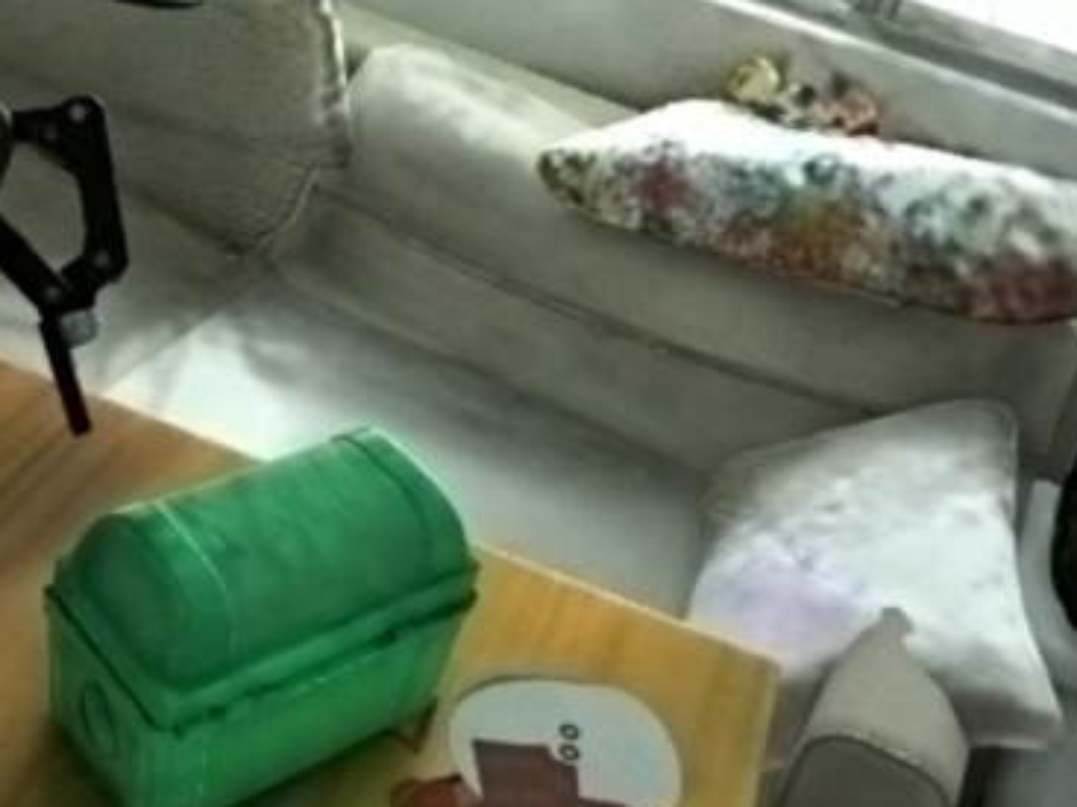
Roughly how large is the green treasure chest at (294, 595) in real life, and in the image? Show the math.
Physical size ≈ 15.9 cm
Edge pixels: (55, 715), (457, 515)
Apparent size = √((457 − 55)² + (715 − 515)²) = 449 px
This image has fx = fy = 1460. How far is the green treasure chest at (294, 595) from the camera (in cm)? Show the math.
Distance from the camera = focal length × physical size / apparent size = 1460 × 15.9 / 449 = 51.7 cm
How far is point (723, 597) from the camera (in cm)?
148.5
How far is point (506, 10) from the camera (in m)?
2.204
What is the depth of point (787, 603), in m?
1.430
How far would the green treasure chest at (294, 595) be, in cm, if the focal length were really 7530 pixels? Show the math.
Distance from the camera = focal length × physical size / apparent size = 7530 × 15.9 / 449 = 266.7 cm
